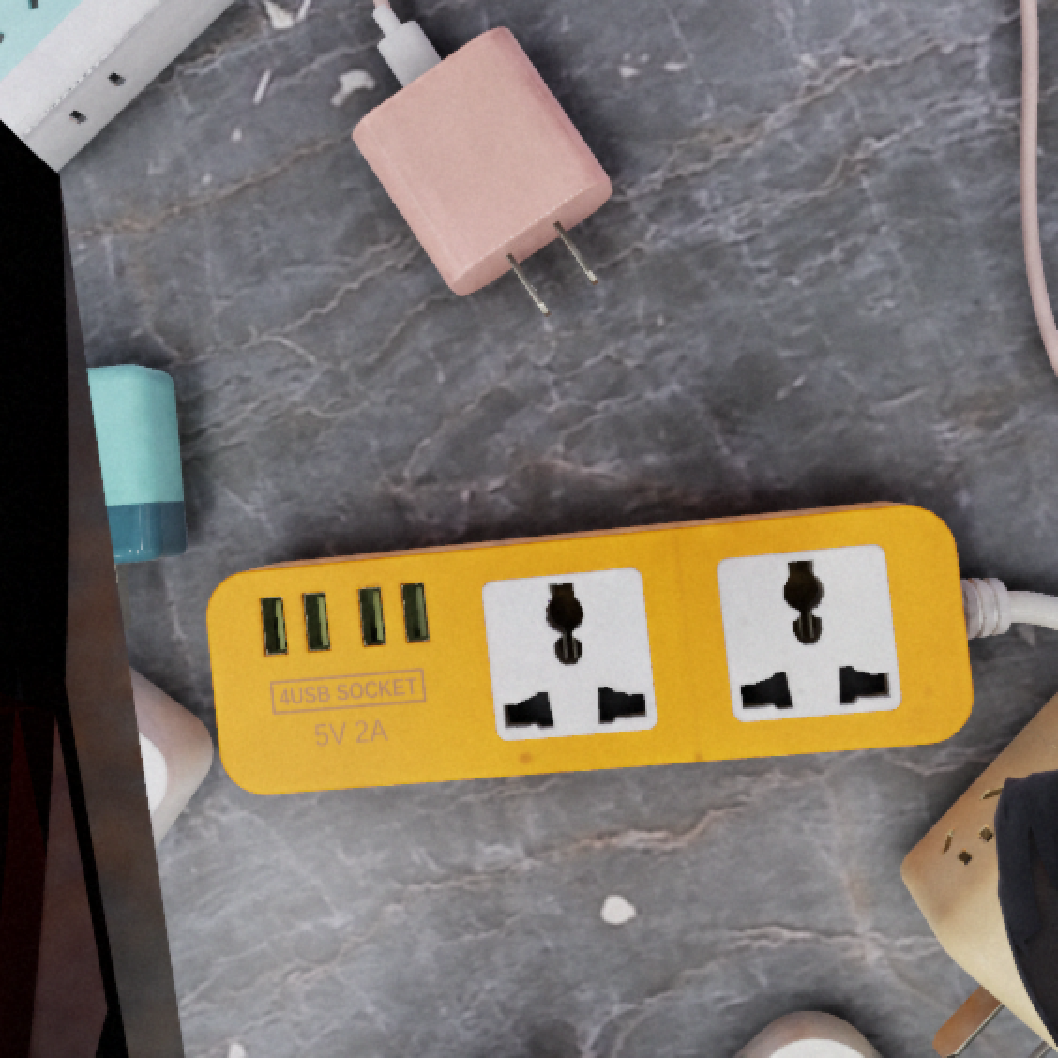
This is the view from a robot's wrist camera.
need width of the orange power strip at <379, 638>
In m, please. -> 0.050 meters
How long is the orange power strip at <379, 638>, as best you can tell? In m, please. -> 0.171 meters
